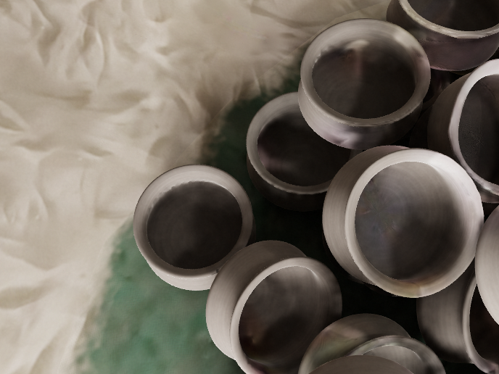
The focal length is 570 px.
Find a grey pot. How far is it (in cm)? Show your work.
Pixel: (355, 58)
Edges: (341, 146), (383, 20)
Span in pixels = √((383 - 341)² + (146 - 20)²) = 133 px
Physical span ≈ 19.0 cm
Distance from the camera = focal length × physical span / span in pixels = 570 × 19.0 / 133 = 81.4 cm
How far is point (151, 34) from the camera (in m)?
1.113
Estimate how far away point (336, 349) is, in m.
0.728
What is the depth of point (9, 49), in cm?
113.1
